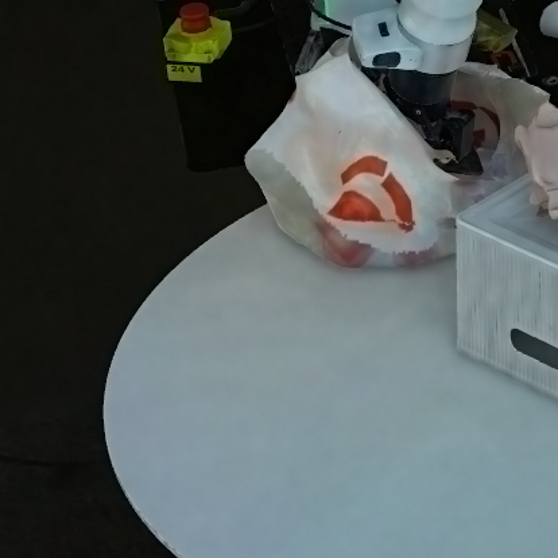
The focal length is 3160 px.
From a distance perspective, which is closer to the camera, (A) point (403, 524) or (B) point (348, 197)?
(A) point (403, 524)

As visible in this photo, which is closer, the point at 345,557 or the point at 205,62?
the point at 345,557

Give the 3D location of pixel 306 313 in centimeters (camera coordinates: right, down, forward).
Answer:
(3.0, 3.8, 347.9)

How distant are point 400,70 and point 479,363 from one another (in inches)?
14.50

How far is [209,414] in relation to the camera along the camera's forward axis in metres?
3.331

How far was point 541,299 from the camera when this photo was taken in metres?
3.248

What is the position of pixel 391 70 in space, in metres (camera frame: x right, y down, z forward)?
(0.126, -0.234, 3.547)

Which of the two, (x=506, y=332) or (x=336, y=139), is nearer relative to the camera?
(x=506, y=332)

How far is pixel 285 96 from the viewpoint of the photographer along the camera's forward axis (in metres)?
3.899

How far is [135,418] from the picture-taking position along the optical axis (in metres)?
3.338

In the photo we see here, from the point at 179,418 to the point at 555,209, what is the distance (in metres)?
0.462

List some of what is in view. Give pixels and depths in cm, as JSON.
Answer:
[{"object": "stop switch", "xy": [189, 49], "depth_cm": 391.8}]

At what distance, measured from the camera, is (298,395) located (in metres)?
3.344

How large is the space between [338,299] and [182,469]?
13.48 inches

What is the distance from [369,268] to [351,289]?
0.045 m

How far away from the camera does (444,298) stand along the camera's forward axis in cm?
347.7

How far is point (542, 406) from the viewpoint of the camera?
129.26 inches

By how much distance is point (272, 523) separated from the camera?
3.157m
